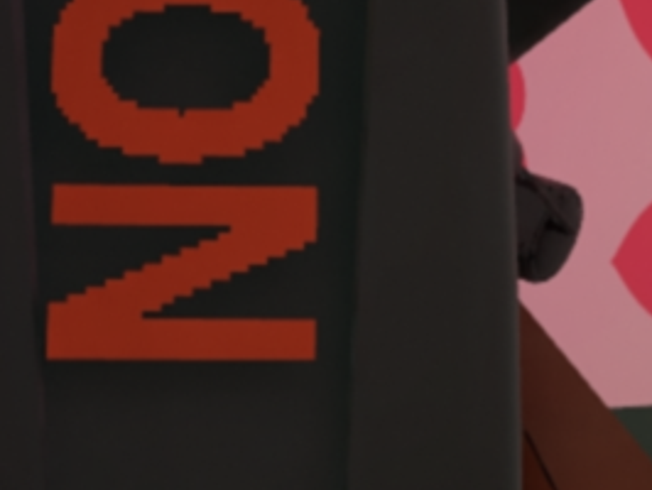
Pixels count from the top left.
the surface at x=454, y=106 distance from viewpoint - 0.040 meters
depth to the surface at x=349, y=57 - 0.042 meters
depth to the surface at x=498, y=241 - 0.040 meters
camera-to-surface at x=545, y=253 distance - 0.558 meters
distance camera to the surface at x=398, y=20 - 0.040 meters
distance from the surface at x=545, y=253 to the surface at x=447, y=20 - 0.533 meters
